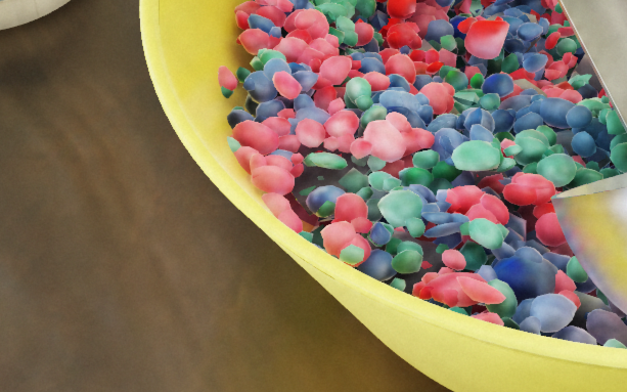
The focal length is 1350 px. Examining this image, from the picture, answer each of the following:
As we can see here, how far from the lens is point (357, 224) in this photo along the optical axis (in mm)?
221

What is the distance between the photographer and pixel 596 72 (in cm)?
23.5

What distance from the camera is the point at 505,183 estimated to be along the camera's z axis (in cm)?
23.4

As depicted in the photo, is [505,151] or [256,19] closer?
[505,151]

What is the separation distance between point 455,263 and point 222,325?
0.069m

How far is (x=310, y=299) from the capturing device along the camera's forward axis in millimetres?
273

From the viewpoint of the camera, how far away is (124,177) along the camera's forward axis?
0.300 m

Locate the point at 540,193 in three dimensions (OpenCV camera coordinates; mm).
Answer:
(39, 0, 229)

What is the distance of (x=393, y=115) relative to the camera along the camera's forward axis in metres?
0.237

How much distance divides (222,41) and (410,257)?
0.066 meters

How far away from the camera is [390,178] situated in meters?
0.232

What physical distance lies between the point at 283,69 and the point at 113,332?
6.7 centimetres

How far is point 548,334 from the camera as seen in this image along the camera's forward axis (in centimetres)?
21.4

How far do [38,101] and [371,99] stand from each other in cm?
10.6

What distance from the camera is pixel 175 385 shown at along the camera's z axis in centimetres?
26.2

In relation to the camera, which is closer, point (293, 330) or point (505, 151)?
point (505, 151)

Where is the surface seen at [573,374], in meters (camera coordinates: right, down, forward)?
(0.036, 0.025, 0.189)

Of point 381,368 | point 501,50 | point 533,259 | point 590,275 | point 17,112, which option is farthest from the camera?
point 17,112

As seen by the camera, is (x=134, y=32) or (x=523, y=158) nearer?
(x=523, y=158)

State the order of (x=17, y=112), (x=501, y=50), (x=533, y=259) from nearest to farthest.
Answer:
(x=533, y=259) → (x=501, y=50) → (x=17, y=112)

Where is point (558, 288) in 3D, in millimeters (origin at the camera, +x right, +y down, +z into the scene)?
(39, 15, 215)

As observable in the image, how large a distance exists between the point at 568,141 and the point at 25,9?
15.0 centimetres

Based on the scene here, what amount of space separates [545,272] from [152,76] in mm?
71
